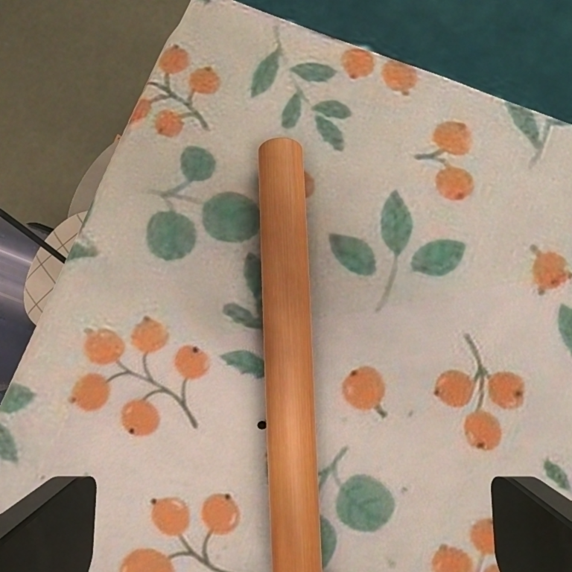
- How far from the camera would you say the rolling pin located at (278, 248) is?
- 0.141 metres
- depth of point (232, 556)
- 0.152 metres
- Compute the depth of point (334, 392) in camera coordinates.
- 0.160 metres
- distance camera point (570, 118)
- 0.177 metres
- Point (124, 465) and point (9, 219): which of them is farther from the lens?
- Point (9, 219)
- Please estimate how far the rolling pin located at (278, 248) lies from point (232, 556).
- 0.172 metres
- does the camera sit more than 0.08 metres from point (462, 392)
- Yes
- Check whether the distance from the camera to point (140, 508) is below 0.3 metres.
- Yes
